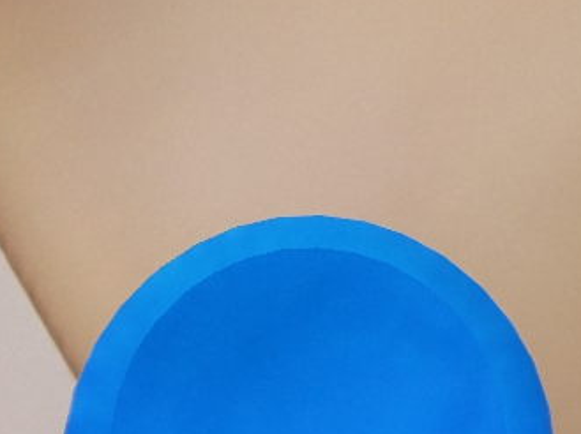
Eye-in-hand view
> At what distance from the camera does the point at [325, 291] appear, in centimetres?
5.7 cm.
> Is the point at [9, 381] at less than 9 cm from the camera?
No.
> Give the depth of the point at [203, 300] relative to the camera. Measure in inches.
2.3 in.
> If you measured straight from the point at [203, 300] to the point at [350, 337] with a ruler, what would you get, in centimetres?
0.7 cm.
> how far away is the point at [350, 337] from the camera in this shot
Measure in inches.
2.2 in.
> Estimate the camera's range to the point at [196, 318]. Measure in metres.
0.057 m.
